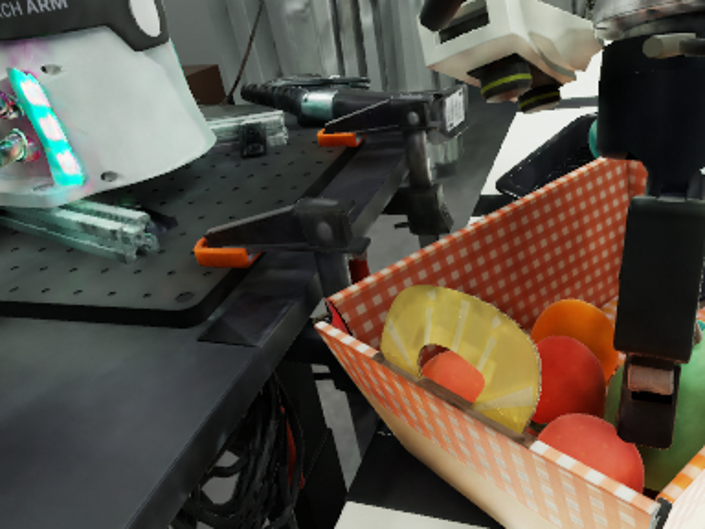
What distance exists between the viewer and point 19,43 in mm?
430

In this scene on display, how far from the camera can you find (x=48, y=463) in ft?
0.92

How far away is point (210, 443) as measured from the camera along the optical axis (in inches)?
11.41

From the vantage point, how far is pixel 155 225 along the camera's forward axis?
17.26 inches

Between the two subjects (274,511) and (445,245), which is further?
(274,511)

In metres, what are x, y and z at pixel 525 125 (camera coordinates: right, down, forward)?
(0.221, -0.177, 0.811)

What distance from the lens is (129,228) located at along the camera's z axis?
418 mm

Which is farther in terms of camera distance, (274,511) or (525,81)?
(274,511)

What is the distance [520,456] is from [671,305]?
76 mm

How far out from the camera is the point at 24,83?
0.42 m

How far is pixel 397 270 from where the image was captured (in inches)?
13.34

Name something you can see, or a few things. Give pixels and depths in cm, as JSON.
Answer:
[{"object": "cables", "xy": [259, 476], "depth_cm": 36.2}]

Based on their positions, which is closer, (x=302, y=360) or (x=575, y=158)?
(x=302, y=360)

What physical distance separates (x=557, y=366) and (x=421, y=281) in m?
0.08

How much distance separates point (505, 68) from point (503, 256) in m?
0.14

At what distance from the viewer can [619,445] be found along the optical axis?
26.5 centimetres

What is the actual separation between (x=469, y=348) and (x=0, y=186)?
39.4 centimetres

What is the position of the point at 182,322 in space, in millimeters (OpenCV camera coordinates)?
(-93, 32, 356)
